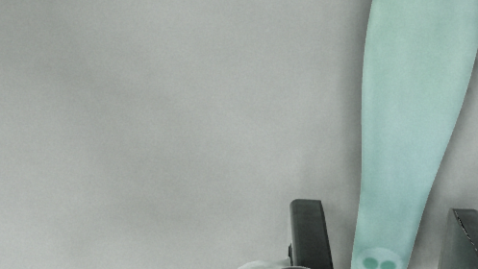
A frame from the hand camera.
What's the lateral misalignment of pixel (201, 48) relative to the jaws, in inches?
1.6 inches to the left

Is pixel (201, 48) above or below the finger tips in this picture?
above

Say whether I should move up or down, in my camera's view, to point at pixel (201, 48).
up

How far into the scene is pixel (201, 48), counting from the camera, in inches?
6.3 inches

